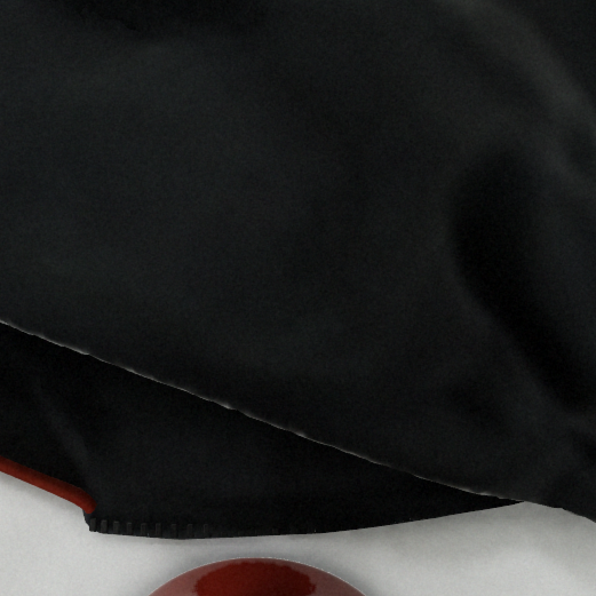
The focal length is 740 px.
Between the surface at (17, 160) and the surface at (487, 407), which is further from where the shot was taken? the surface at (487, 407)
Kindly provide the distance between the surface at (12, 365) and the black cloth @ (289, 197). 87 mm
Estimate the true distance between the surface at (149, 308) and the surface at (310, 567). 90 mm
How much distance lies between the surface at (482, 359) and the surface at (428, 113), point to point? 51 mm
